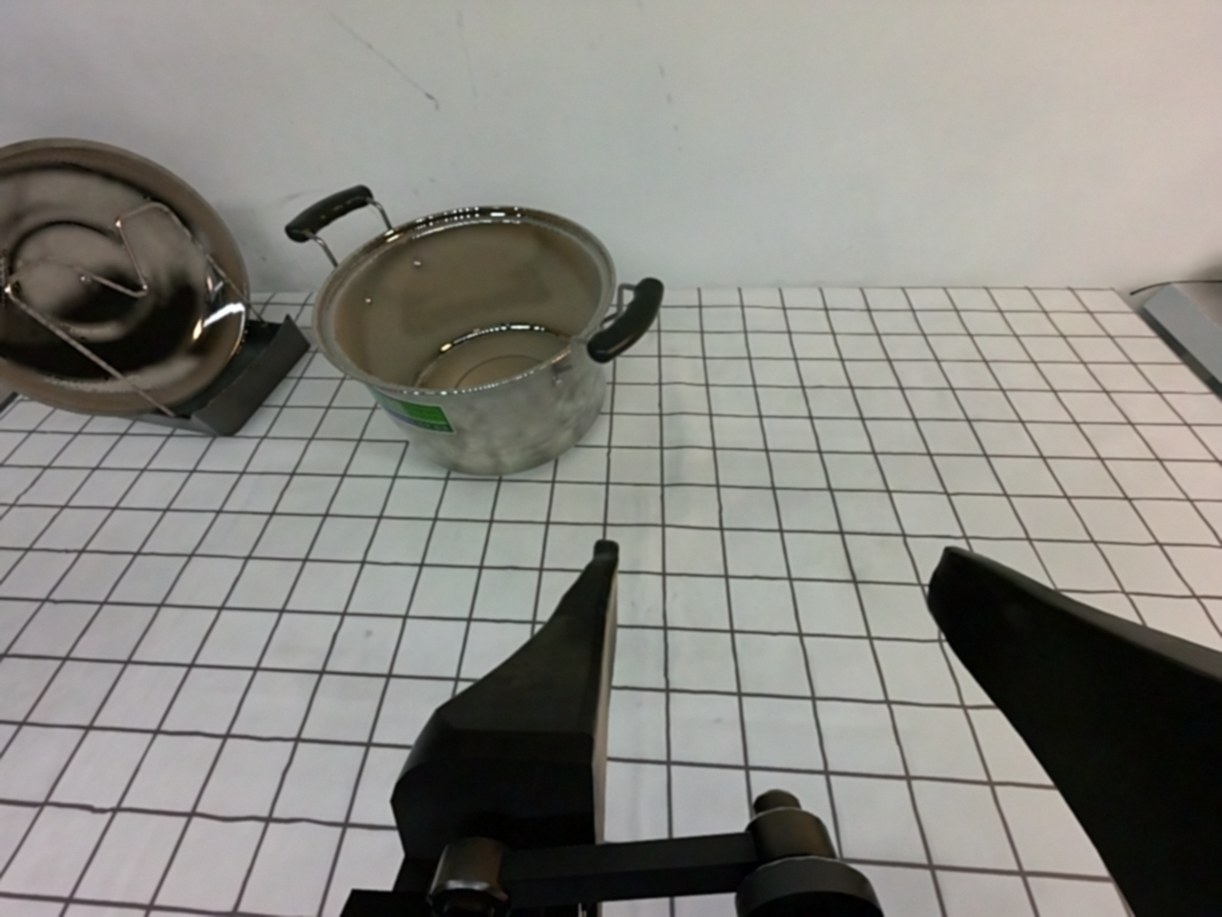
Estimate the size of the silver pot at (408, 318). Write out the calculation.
Real size ≈ 27.9 cm
Edges: (294, 218), (604, 401)
Size in pixels = √((604 - 294)² + (401 - 218)²) = 360 px
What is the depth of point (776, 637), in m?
0.303
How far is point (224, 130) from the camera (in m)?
0.397
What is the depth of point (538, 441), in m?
0.348
